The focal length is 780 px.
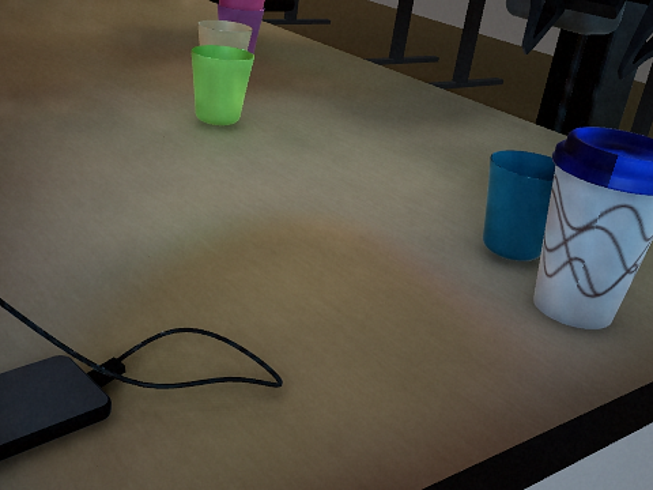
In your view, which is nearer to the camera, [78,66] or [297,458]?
[297,458]

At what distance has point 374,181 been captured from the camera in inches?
34.07

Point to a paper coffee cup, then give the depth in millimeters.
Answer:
[587,230], 591 millimeters

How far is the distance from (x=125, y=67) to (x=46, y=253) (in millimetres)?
619

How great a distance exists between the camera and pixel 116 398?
1.529 feet

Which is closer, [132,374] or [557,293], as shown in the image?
[132,374]

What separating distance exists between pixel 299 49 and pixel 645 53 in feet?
2.725

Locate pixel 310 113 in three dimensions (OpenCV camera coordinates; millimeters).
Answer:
(-22, -180, 1072)

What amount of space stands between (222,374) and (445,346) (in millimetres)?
170

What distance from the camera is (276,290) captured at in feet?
2.013

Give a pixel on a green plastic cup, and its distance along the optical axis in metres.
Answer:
[223, 90], 0.938 metres

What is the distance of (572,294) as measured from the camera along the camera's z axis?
618mm

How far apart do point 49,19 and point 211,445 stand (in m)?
1.170

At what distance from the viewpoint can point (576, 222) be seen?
0.594m

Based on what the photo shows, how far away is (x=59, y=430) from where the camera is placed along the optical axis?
0.424m

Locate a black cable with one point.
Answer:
(117, 369)

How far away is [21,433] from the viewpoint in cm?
41.2

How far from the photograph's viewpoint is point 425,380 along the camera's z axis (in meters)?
0.532

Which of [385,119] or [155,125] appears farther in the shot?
[385,119]

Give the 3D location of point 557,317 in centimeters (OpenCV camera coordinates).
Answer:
(18.3, 5.8, 63.3)
